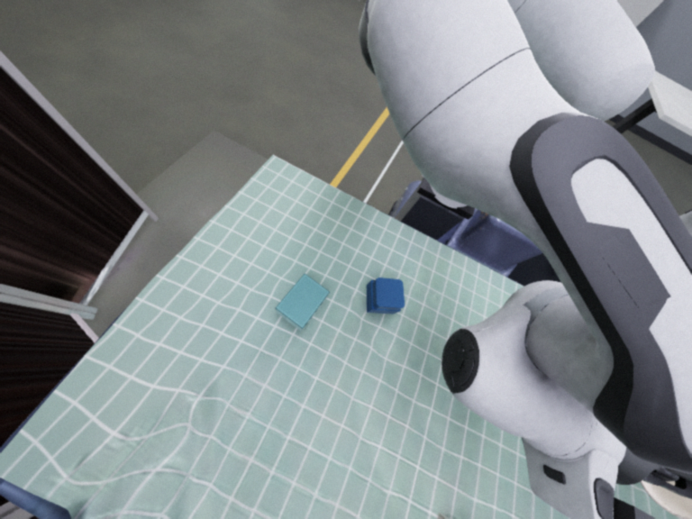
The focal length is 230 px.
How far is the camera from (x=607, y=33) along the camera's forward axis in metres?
0.30

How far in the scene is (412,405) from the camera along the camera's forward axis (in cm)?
44.1

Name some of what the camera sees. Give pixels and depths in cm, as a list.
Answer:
- blue box [377, 295]: 45.1 cm

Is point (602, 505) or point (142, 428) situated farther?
point (142, 428)

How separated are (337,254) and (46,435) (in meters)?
0.52

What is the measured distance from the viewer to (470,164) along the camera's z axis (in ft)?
0.57

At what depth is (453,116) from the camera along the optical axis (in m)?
0.17

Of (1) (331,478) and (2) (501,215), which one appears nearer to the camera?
(2) (501,215)

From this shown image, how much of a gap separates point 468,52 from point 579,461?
0.38 m

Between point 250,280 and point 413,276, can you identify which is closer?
point 250,280

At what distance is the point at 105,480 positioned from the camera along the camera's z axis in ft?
1.03

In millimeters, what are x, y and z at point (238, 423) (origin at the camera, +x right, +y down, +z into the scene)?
(-176, 267, 374)

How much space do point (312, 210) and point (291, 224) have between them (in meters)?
0.07

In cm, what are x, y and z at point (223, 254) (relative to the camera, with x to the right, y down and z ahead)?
(-25.5, -1.0, 47.4)

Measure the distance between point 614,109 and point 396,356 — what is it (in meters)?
0.53

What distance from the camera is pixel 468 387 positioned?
0.23 meters

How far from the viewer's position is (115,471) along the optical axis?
321 millimetres

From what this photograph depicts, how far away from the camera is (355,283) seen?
51.4 centimetres
